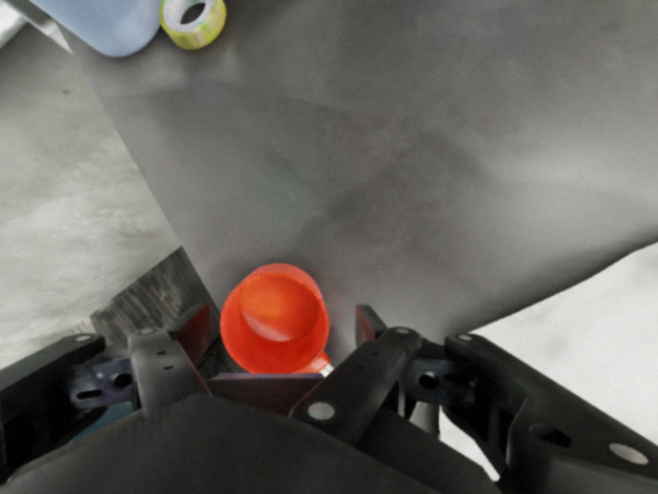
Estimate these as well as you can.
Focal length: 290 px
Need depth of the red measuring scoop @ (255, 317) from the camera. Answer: Around 170 millimeters
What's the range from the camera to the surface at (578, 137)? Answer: Around 172 millimeters
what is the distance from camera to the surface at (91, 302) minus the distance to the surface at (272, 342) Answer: Around 876 millimeters
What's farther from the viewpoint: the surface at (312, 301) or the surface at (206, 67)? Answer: The surface at (206, 67)
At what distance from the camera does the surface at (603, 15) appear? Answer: Around 177 millimeters
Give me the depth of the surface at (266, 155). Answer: Around 191 millimeters
